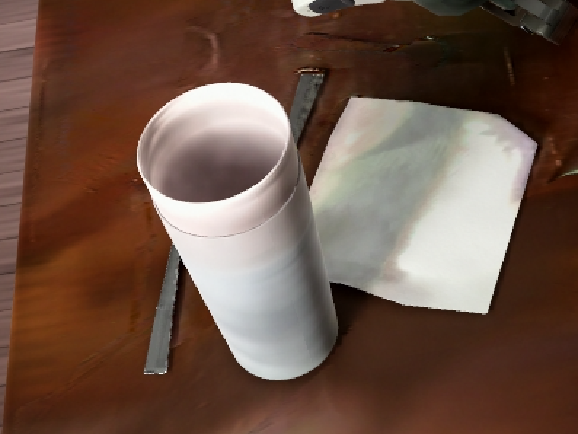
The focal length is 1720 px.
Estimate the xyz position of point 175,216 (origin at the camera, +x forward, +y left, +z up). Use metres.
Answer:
(0.961, 0.064, 0.000)

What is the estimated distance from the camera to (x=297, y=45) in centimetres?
127.7

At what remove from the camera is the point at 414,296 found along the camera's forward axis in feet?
3.64

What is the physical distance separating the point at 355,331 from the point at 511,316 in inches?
3.94

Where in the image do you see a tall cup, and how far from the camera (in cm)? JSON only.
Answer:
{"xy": [275, 309], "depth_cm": 102.9}

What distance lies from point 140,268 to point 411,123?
21.3cm

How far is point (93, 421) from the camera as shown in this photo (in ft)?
3.64

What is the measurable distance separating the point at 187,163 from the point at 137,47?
1.005 ft

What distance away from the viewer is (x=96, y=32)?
1.33 meters

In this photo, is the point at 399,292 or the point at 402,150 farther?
the point at 402,150

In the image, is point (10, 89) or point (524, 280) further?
point (10, 89)

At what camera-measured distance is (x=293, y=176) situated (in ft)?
3.18

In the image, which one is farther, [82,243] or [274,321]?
[82,243]

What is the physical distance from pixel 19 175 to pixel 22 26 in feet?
0.92

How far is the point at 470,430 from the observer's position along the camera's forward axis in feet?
3.44

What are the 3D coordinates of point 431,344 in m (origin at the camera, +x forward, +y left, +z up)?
(1.094, -0.091, -0.081)

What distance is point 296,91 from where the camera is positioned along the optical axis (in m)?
1.24

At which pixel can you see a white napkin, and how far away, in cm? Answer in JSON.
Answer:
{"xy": [379, 208], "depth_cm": 115.9}

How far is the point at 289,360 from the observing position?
107.7 centimetres

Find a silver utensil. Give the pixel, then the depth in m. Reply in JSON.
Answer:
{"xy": [310, 93], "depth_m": 1.239}
